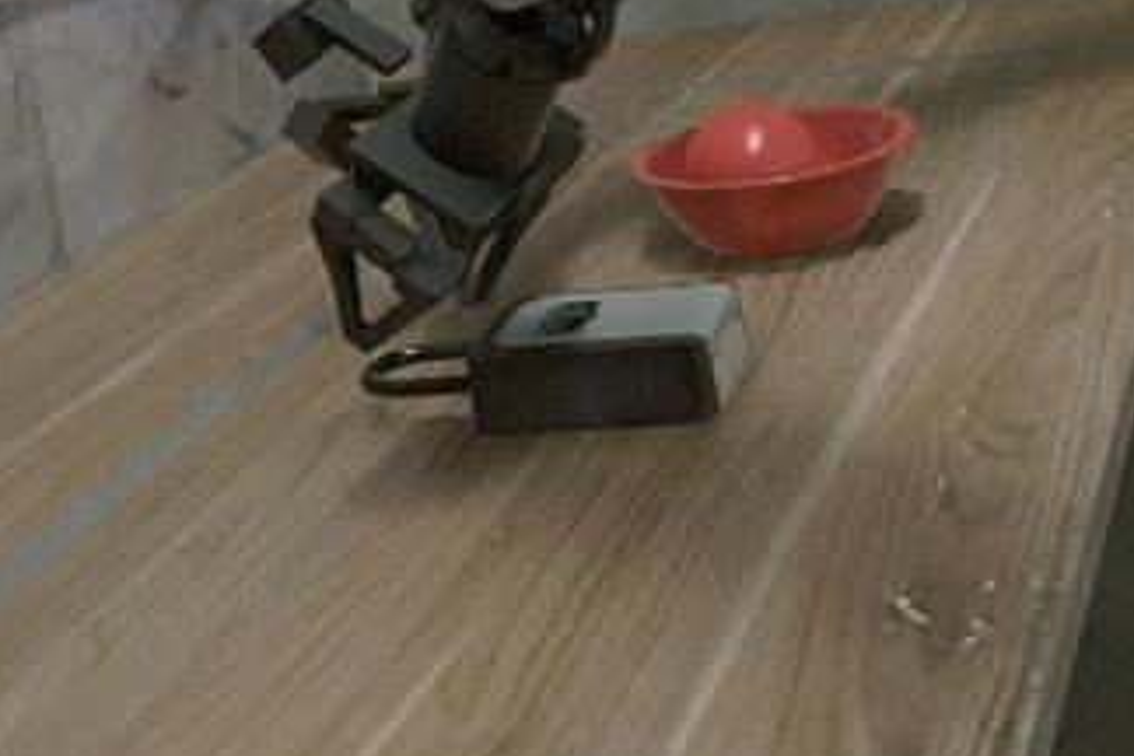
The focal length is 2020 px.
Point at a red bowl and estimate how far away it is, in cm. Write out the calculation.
Location: (810, 208)
Edges: (665, 208), (895, 159)
Span in the image = √((895 - 665)² + (208 - 159)²) = 235 px
Actual span ≈ 13.0 cm
Depth = focal length · actual span / span in the image = 2020 · 13.0 / 235 = 111.7 cm
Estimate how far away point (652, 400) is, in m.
0.923
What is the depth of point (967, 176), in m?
1.217
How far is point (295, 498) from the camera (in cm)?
92.6
